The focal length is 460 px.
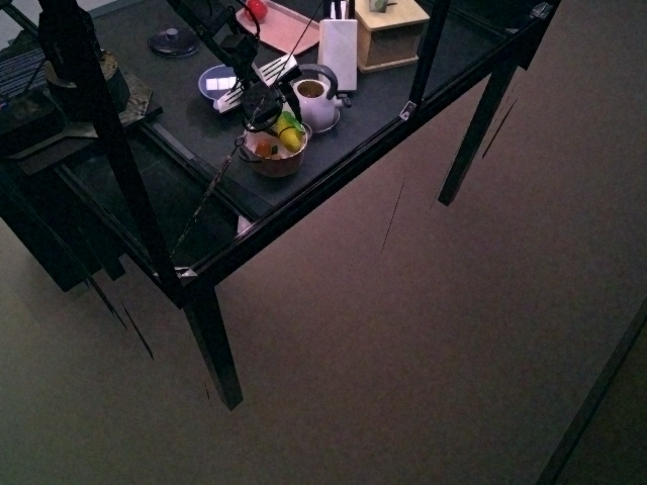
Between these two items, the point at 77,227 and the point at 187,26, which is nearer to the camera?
the point at 187,26

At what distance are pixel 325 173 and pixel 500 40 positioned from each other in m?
0.683

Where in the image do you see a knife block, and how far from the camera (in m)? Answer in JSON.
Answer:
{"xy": [333, 39], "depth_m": 0.939}

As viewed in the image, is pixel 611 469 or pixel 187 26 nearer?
pixel 611 469

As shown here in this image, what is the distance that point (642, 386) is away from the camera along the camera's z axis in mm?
1158

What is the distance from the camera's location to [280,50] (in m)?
1.063

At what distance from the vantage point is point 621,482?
915 millimetres

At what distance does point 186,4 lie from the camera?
0.634 m

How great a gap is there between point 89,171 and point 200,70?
35.0 cm

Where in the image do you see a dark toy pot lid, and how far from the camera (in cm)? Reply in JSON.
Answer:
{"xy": [178, 45], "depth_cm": 104.1}

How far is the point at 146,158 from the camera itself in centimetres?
86.2

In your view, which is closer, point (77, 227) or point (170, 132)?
point (170, 132)

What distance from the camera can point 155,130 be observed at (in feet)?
2.874

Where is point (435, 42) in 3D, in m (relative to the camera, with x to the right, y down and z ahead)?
(0.202, -0.360, 0.825)

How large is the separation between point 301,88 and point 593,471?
108.3cm

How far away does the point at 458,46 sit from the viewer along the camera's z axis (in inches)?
45.03

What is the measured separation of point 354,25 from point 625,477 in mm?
1062

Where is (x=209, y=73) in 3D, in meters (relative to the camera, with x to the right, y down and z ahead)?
(-0.234, -0.349, 0.942)

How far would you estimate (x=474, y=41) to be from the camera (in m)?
1.161
